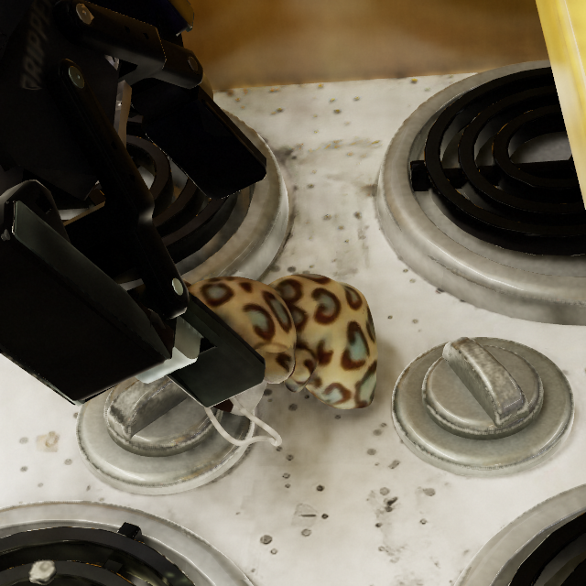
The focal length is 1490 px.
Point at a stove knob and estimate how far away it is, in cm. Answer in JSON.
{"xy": [461, 406], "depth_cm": 43.0}
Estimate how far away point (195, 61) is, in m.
0.428
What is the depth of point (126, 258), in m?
0.377
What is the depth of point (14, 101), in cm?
34.5
